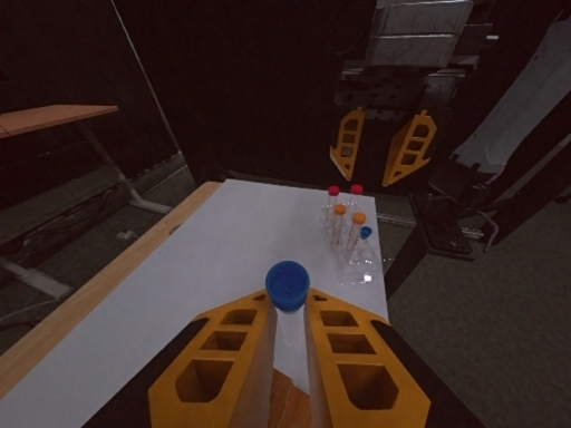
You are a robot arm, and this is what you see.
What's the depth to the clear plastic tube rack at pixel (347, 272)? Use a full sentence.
The distance from the camera to the clear plastic tube rack at pixel (347, 272) is 29.3 centimeters.
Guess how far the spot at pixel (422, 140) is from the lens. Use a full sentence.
From the viewpoint of this photo, the spot at pixel (422, 140) is 14.9 centimeters away.
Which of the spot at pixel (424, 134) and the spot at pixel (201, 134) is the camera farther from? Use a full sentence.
Comparing the spot at pixel (201, 134) and the spot at pixel (424, 134), the more distant object is the spot at pixel (201, 134).
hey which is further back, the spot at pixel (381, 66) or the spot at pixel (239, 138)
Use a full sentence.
Of the spot at pixel (381, 66) and the spot at pixel (239, 138), the one farther from the camera is the spot at pixel (239, 138).
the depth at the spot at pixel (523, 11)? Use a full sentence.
The depth of the spot at pixel (523, 11) is 65.6 centimeters.
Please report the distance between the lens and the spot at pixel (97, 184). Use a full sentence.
The range from the camera to the spot at pixel (97, 184) is 130.1 centimeters.
